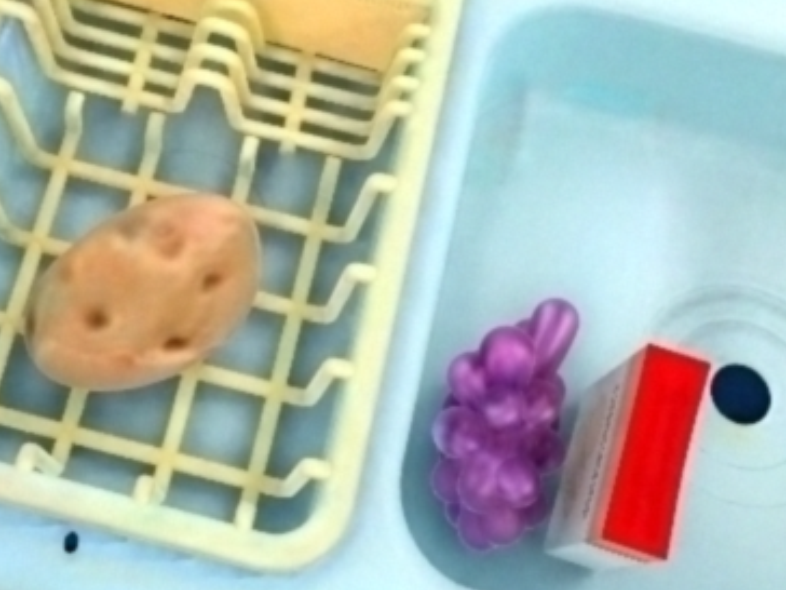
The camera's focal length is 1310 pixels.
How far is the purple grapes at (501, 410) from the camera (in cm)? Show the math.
True size ~ 5.9 cm
Opposite edges: (488, 550), (510, 326)
Size in pixels = sqrt((510 - 488)**2 + (550 - 326)**2) = 225 px
Distance = focal length * true size / size in pixels = 1310 * 5.9 / 225 = 34.4 cm
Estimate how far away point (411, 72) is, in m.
0.408
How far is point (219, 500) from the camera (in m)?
0.363
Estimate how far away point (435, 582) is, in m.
0.308
